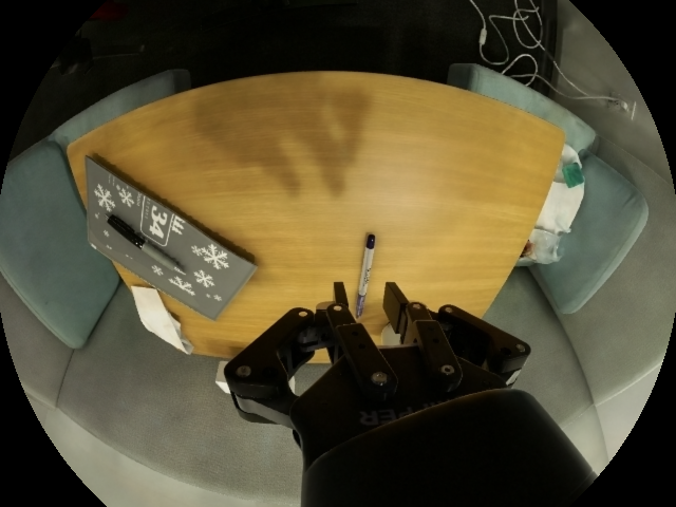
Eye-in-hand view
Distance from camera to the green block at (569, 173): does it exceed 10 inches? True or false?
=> true
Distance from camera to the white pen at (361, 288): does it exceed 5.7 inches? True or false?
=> true
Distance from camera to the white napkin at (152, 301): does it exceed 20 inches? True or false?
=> false
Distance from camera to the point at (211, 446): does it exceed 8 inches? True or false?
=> true
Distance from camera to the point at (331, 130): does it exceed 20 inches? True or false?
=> false
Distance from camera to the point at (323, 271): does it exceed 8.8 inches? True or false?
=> true
